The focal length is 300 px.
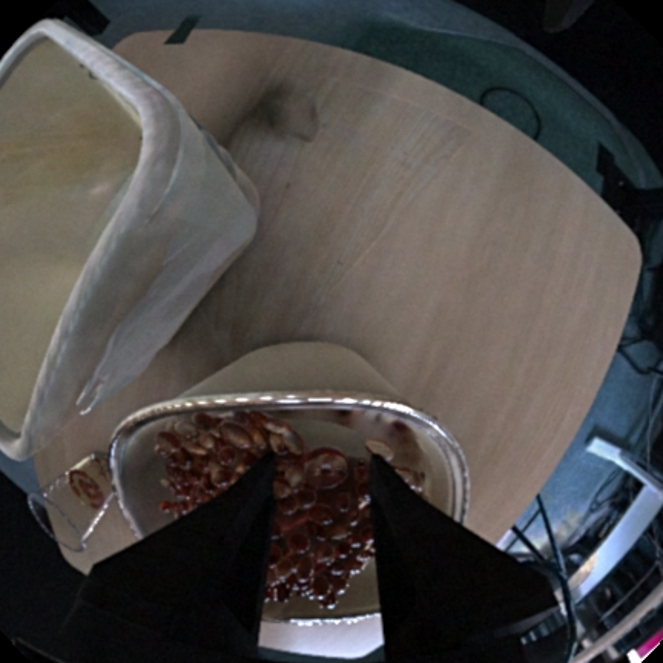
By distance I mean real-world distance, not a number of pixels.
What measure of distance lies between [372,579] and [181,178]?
20.3cm

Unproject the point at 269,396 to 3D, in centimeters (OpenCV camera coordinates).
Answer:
(-1.8, 1.9, 8.4)

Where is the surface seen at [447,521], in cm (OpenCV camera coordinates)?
(2.5, 4.1, 5.3)

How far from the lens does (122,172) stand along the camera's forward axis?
0.17m

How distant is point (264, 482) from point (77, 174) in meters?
0.23

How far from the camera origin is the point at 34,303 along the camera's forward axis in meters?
0.13

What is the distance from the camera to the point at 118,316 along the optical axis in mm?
87

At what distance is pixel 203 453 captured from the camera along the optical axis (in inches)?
4.28

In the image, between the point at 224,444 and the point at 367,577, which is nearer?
the point at 224,444

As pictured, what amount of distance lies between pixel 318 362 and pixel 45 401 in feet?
0.37

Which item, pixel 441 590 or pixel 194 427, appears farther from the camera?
pixel 194 427

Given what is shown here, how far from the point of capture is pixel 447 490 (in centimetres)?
10.2

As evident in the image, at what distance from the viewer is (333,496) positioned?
10.7cm

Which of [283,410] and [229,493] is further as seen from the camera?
[283,410]

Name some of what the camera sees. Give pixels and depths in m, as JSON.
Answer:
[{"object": "cream square bin", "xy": [117, 277], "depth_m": 0.066}, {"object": "clear plastic cup", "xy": [57, 504], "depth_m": 0.143}]

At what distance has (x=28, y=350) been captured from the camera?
0.11 metres

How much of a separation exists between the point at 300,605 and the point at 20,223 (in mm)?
301

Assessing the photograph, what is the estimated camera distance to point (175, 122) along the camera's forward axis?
5.5cm
